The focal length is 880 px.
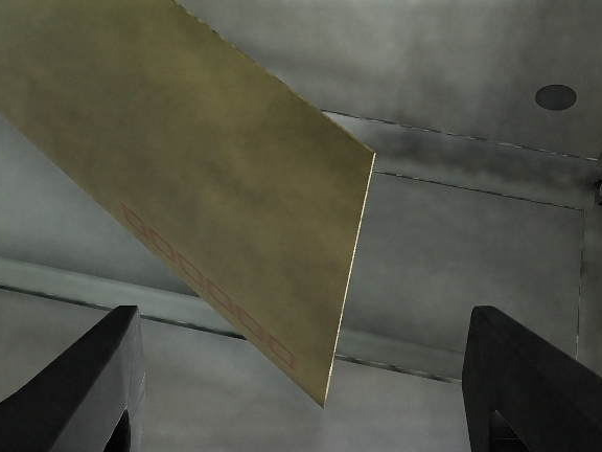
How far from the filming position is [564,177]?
306 millimetres

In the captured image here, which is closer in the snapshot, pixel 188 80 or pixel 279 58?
pixel 188 80

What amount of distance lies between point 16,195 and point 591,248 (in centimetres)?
19.3

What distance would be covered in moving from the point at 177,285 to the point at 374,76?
0.092 metres

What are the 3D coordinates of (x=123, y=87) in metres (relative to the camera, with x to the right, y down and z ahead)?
(-0.034, -0.027, 0.168)

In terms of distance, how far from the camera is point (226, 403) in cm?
21.5

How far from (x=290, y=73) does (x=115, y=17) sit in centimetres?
14.4

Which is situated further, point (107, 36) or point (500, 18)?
point (500, 18)

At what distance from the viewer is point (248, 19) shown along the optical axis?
0.273m

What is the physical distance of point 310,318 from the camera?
179 mm

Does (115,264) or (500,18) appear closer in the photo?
(500,18)

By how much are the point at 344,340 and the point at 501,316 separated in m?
0.139

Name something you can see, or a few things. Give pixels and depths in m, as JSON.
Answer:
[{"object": "brown paper envelope", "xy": [224, 172], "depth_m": 0.158}]

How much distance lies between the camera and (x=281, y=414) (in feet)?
0.703

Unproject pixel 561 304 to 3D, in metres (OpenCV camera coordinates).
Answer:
(0.083, 0.025, 0.285)

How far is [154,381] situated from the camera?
0.219m

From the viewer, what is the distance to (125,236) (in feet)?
0.955

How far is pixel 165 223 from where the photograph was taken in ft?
0.673
